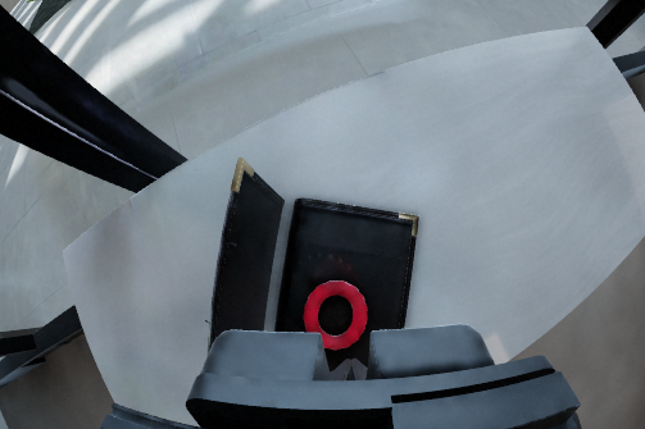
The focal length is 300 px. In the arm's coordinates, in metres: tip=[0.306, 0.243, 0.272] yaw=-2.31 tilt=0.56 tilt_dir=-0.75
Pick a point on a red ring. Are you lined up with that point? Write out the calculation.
Red ring: pixel (355, 305)
Going straight down, the gripper lands at: (349, 312)
Error right in the picture ≈ 0.007 m
Error up in the picture ≈ 0.010 m
Picture right, in the arm's axes = (cos(yaw), sin(yaw)) = (cos(-2.31), sin(-2.31)) = (-0.674, -0.739)
Picture up, in the arm's axes = (-sin(yaw), cos(yaw)) = (0.739, -0.674)
Move = error right × picture right + error up × picture up = 0.007 × (-0.674, -0.739) + 0.010 × (0.739, -0.674) = (0.003, -0.012) m
Goal = tip + move = (0.306, 0.243) + (0.003, -0.012) = (0.309, 0.231) m
Distance to move = √(0.003² + (-0.012)²) = 0.012 m
Lined up (within 0.02 m)? 0.012 < 0.02, so yes
